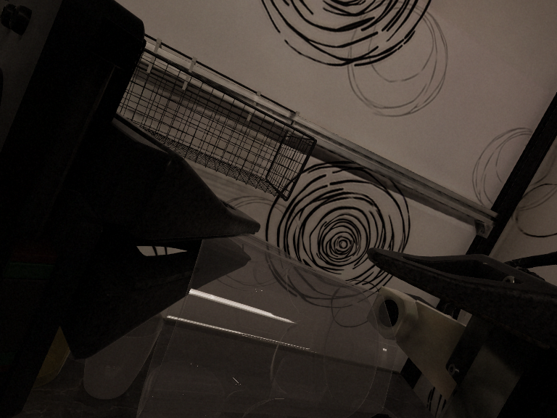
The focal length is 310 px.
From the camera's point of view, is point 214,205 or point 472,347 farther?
point 472,347

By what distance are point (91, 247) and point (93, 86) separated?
34 millimetres

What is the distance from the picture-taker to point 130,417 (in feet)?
1.211

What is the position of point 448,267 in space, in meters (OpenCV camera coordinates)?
(0.090, 0.031, 0.165)

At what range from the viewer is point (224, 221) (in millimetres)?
108

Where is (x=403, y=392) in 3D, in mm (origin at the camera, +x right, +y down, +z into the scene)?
(264, 388, 663)

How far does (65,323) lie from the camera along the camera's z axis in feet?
0.276

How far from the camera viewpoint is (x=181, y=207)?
8.1cm

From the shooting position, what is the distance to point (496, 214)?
2.233 feet

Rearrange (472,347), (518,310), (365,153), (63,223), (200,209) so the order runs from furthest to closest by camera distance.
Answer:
1. (365,153)
2. (472,347)
3. (518,310)
4. (200,209)
5. (63,223)

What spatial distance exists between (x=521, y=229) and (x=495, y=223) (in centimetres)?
4.6

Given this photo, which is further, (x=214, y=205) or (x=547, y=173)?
(x=547, y=173)

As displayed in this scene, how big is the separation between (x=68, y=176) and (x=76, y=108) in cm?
2.8

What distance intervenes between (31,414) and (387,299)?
382mm

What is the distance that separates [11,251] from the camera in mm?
61

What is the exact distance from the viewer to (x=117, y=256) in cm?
9.0

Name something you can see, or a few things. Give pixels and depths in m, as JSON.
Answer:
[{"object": "black wire basket", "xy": [180, 69], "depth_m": 0.337}]

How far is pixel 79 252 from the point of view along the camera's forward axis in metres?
0.067
